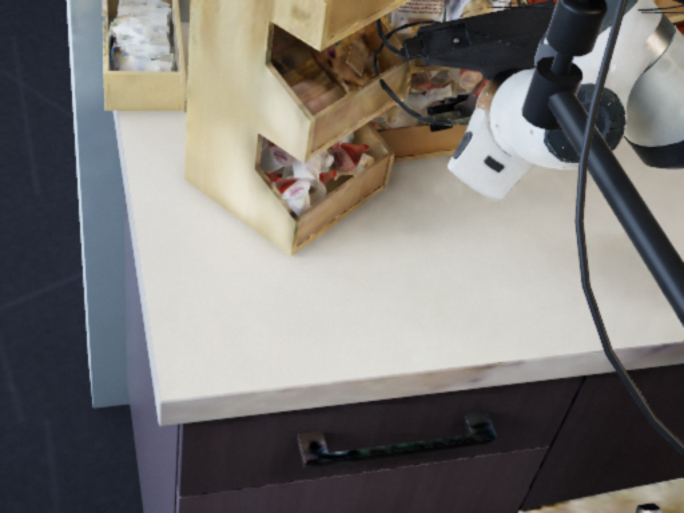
[request] What is the distance between the camera and the small wooden bin at (x=130, y=84)?
Options: 52.4 cm | 119.1 cm | 79.0 cm
[reply] 119.1 cm
[request] quick check: the spot at (x=250, y=261) or the spot at (x=84, y=116) closer to cam?
Options: the spot at (x=84, y=116) | the spot at (x=250, y=261)
[reply] the spot at (x=250, y=261)
[request] does the camera sit more than 300 cm from the spot at (x=22, y=508)
Options: Yes | No
[reply] No
[request] In this picture, how far from the camera is the creamer at (x=290, y=187)?
Options: 60.3 cm | 106.7 cm
[reply] 106.7 cm
[request] distance camera the spot at (x=381, y=227)
Options: 60.1 cm | 114.0 cm
[reply] 114.0 cm
[request] Give me the depth of the spot at (x=136, y=185).
Options: 70.3 cm | 113.3 cm | 182.7 cm
[reply] 113.3 cm
